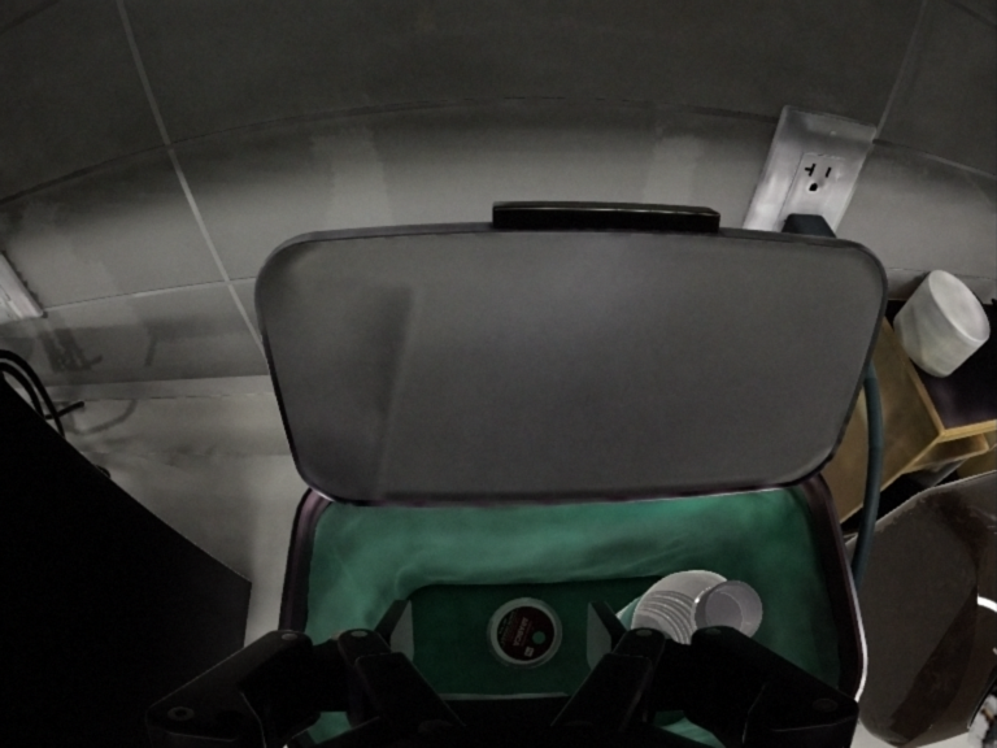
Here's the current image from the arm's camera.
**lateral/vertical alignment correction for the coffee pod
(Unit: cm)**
right 2.0 / down 7.0

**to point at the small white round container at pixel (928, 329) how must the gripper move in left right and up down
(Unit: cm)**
right 27.5 / up 12.6

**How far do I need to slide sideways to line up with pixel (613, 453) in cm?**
right 4.3

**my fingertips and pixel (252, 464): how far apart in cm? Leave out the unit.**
35.9

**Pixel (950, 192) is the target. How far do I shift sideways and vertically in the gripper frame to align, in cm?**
right 32.2 / up 22.6

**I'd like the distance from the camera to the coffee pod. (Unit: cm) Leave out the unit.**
31.3

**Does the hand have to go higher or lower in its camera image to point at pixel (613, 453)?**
up

